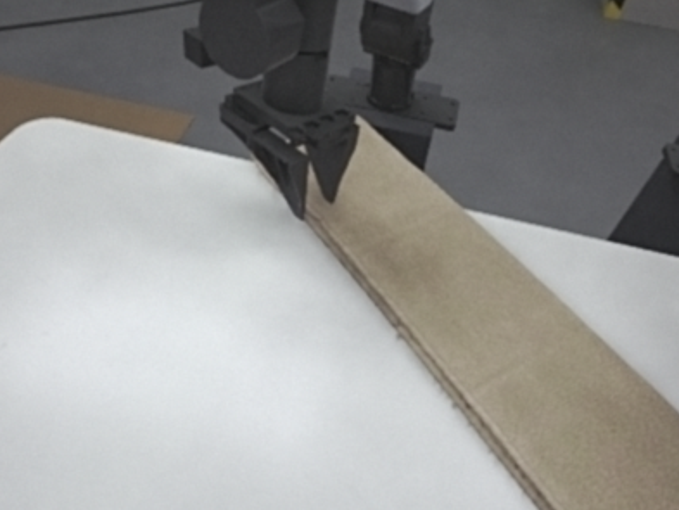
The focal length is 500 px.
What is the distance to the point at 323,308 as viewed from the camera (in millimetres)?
474

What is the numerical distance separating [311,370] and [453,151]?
5.533 feet

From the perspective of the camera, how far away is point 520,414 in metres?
0.402

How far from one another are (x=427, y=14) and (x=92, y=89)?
184.2 cm

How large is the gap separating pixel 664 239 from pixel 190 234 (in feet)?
2.118

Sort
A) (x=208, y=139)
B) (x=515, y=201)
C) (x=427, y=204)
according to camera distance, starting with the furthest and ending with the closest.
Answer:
(x=208, y=139) → (x=515, y=201) → (x=427, y=204)

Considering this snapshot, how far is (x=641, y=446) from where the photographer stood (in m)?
0.389

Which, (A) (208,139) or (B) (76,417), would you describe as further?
(A) (208,139)

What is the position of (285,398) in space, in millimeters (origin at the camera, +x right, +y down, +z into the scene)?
(-44, 119, 411)

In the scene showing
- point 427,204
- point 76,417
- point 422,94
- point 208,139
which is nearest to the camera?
point 76,417

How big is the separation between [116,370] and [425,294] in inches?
11.05

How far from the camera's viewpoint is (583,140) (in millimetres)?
2075

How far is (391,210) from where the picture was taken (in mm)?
558

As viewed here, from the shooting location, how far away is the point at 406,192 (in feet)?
1.901

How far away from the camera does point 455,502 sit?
0.362 metres

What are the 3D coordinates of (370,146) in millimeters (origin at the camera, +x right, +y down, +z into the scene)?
(40, -135, 630)

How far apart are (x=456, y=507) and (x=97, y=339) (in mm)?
326

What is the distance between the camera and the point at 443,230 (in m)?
0.540

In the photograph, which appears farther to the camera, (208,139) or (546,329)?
(208,139)

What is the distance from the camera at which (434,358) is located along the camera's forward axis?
435 millimetres

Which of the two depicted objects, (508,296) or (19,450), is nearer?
(19,450)

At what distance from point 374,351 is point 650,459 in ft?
0.793

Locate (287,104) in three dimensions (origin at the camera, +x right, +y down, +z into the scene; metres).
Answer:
(-0.044, -0.130, 0.446)
